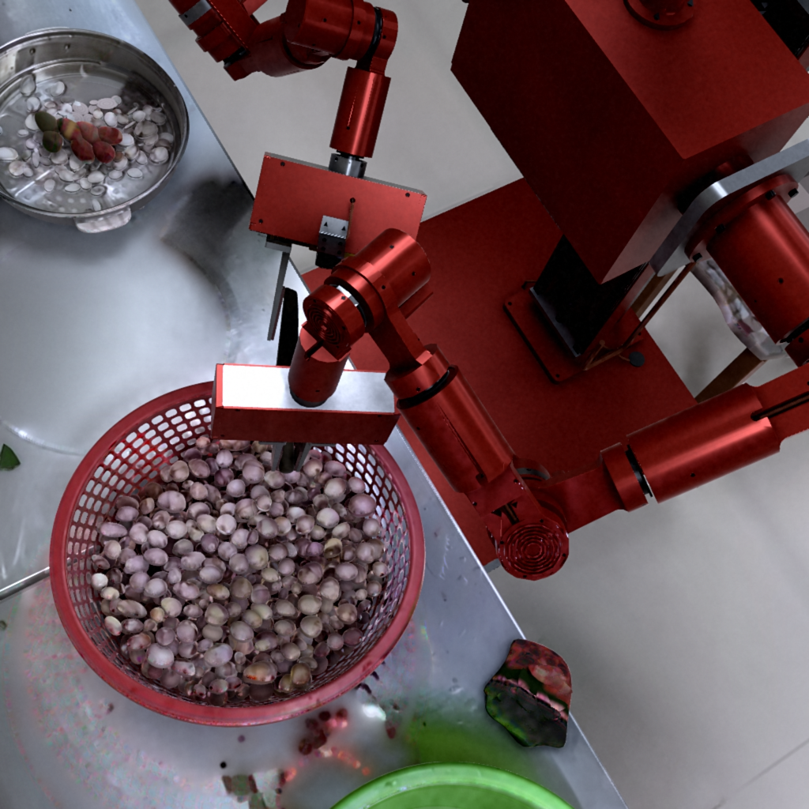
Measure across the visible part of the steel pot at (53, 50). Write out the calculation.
Actual span ≈ 24.9 cm
Opposite edges: (2, 129), (189, 129)
Span in the image = 189 − 2 = 187 px
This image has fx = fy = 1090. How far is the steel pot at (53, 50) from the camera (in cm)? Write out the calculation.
Depth = focal length × actual span / span in the image = 1090 × 24.9 / 187 = 145.1 cm
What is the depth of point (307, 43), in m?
1.002
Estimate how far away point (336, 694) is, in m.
1.086
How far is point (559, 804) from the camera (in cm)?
109.6
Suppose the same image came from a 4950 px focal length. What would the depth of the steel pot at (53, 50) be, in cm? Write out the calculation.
Depth = focal length × actual span / span in the image = 4950 × 24.9 / 187 = 659.1 cm
